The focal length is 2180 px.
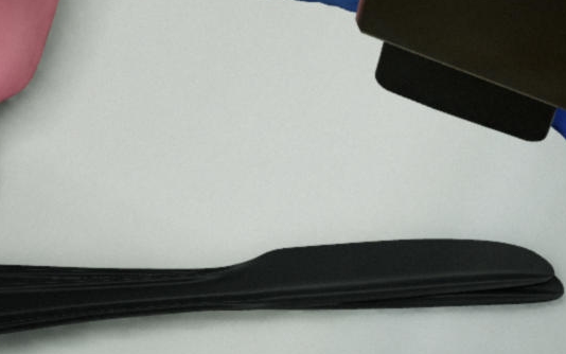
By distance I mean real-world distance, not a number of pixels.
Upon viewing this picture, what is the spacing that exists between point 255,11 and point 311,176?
45 millimetres

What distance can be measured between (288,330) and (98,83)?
74 millimetres

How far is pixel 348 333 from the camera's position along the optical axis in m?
0.48

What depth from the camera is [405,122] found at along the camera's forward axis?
509 mm

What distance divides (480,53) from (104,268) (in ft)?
0.93

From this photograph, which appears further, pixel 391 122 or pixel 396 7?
pixel 391 122

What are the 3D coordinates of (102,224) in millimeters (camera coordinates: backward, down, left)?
(-490, 11, 41)

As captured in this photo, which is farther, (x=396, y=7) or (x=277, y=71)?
(x=277, y=71)

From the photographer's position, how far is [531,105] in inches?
10.15

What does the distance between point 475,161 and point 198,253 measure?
6.9 cm

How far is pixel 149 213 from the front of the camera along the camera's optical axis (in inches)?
19.40

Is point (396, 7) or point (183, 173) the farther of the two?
point (183, 173)

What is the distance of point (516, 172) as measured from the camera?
0.51m

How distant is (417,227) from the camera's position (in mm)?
498

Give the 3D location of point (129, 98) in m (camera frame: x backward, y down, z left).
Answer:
(-0.505, -0.018, 0.035)

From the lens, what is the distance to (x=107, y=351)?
0.48 meters

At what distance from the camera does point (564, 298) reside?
49.5 cm
